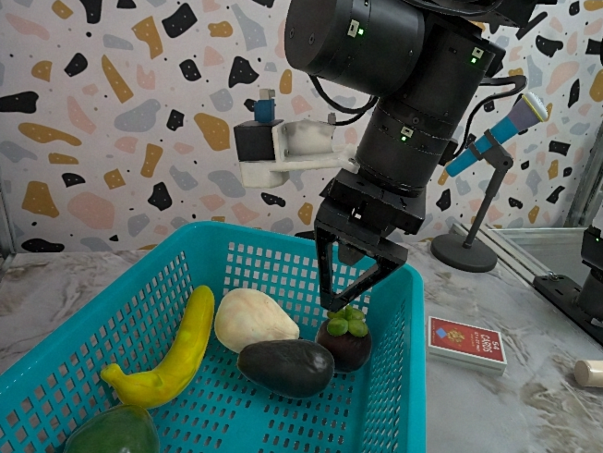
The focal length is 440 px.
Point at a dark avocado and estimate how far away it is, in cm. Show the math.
Location: (307, 367)
Opposite edges: (238, 369), (334, 369)
Apparent size = 334 - 238 = 96 px
Actual size: about 9.0 cm
Depth = focal length * actual size / apparent size = 440 * 9.0 / 96 = 41.2 cm
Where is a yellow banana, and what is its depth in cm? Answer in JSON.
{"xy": [174, 364], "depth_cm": 38.9}
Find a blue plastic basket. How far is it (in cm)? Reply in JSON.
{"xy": [406, 299], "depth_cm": 43.0}
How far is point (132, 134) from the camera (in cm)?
60.3
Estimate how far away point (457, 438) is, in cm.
41.1
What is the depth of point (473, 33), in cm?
27.8
